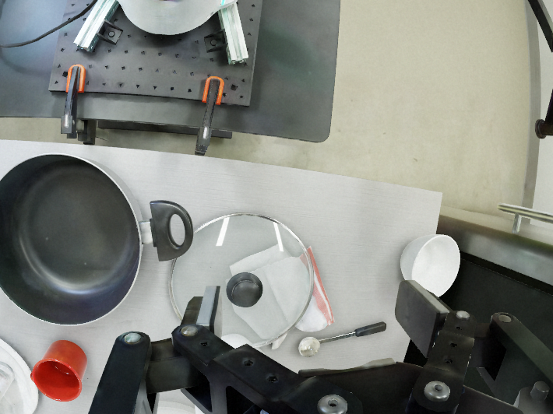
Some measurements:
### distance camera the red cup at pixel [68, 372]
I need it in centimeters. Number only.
50.9

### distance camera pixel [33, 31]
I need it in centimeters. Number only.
39.2

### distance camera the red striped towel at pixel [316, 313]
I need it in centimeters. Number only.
58.8

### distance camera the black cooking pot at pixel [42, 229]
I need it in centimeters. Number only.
47.1

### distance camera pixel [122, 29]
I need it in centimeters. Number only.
42.4

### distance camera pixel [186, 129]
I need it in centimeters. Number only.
130.9

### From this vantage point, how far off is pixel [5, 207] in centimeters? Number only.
41.2

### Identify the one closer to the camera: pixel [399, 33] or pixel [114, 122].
pixel [114, 122]

